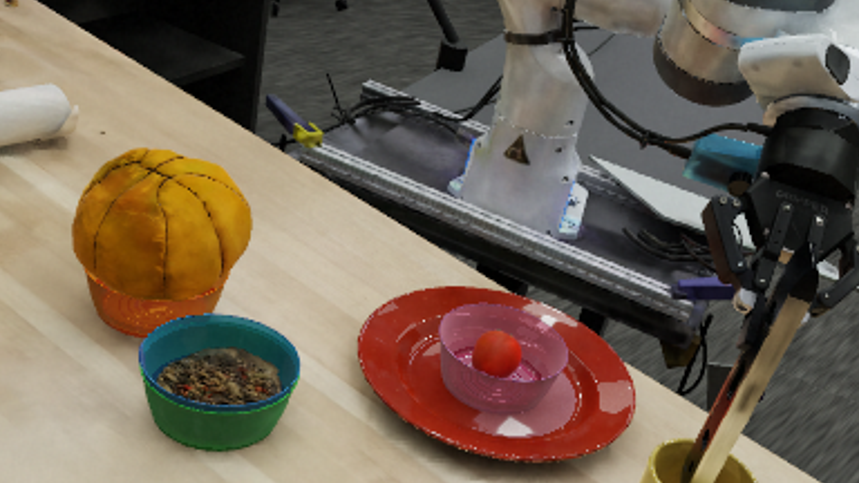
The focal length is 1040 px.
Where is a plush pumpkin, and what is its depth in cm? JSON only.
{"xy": [162, 240], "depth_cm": 81.9}
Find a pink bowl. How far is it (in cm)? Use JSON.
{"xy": [522, 327], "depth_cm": 99.0}
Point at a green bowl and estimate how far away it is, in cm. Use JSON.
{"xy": [256, 421], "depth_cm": 78.8}
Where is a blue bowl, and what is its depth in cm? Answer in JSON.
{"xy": [195, 329], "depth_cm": 84.5}
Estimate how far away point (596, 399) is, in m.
0.969
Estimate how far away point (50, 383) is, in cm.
81.1
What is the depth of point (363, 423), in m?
0.873
